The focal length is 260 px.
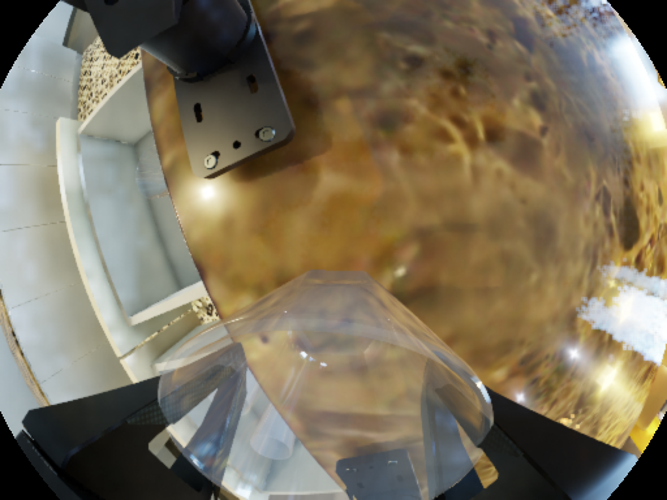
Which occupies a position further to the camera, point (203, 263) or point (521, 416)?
point (203, 263)

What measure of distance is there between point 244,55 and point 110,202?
35.0 centimetres

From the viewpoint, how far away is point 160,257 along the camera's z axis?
386 mm

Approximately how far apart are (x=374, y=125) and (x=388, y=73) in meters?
0.043

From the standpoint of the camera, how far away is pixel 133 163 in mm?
365

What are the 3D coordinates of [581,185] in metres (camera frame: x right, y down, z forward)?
(0.217, -0.056, 0.142)

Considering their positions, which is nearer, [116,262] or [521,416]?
[521,416]

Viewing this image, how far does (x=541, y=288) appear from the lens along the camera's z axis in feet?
0.529

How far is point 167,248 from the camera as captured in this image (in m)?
0.399

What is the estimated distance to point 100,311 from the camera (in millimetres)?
239

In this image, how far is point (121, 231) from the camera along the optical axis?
0.309 metres

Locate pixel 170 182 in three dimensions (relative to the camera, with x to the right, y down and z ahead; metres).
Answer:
(-0.132, -0.054, 0.172)

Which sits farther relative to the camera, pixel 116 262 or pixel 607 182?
pixel 116 262

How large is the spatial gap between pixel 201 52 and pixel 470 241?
212mm

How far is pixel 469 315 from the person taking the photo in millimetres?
170

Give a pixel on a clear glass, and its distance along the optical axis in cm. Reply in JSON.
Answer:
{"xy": [269, 393], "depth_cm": 8.7}

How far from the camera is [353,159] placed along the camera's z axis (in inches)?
6.26

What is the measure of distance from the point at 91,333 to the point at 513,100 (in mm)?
2120
